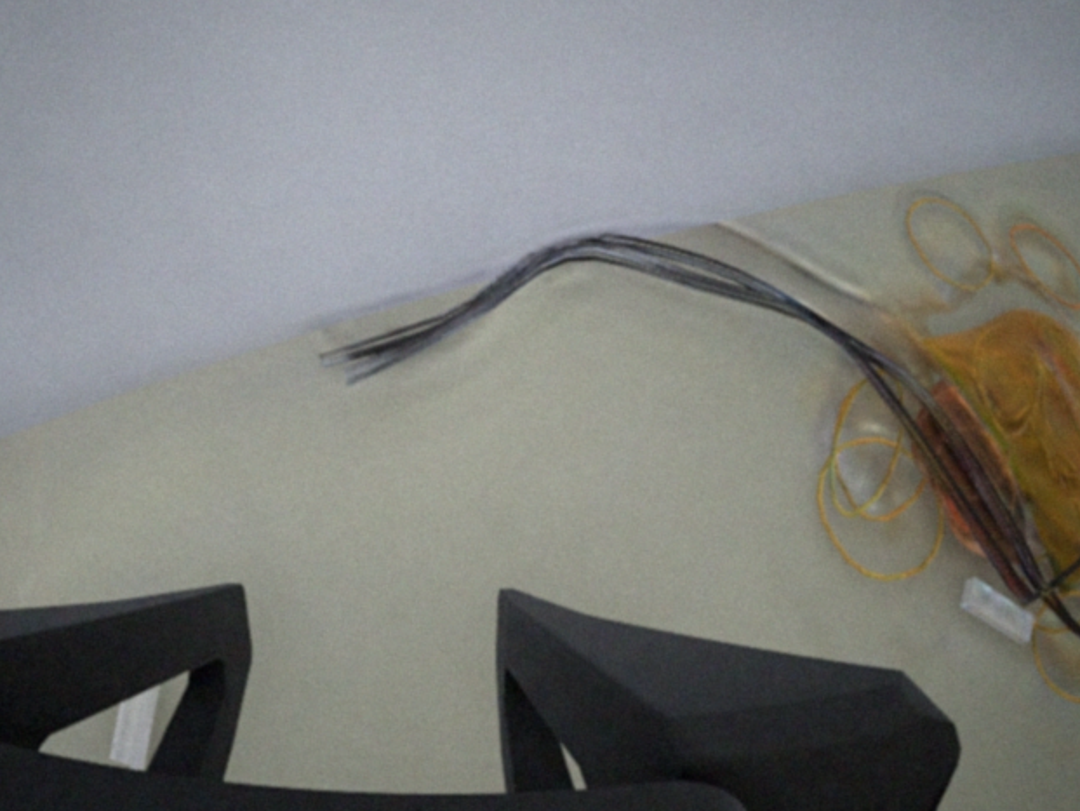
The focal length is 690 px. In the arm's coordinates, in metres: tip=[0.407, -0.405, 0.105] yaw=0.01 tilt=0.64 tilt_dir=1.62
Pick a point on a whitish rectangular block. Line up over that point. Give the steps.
Whitish rectangular block: pixel (999, 609)
Where the gripper would land: (399, 649)
Offset right in the picture ≈ 0.165 m
Offset up in the picture ≈ -0.005 m, ignoring height (the point only appears above the landing spot because of the viewpoint)
Picture right, in the arm's axes = (cos(yaw), sin(yaw)) = (cos(0.01), sin(0.01)) = (1.000, 0.010)
Picture up, in the arm's axes = (-sin(yaw), cos(yaw)) = (-0.010, 1.000)
Move = offset right × picture right + offset up × picture up = 0.165 × (1.000, 0.010) + (-0.005) × (-0.010, 1.000) = (0.165, -0.003) m
New position = tip + move = (0.407, -0.405) + (0.165, -0.003) = (0.572, -0.408) m
Distance to move = √(0.165² + (-0.003)²) = 0.165 m
Lined up already (within 0.02 m)? 0.165 ≥ 0.02, so no
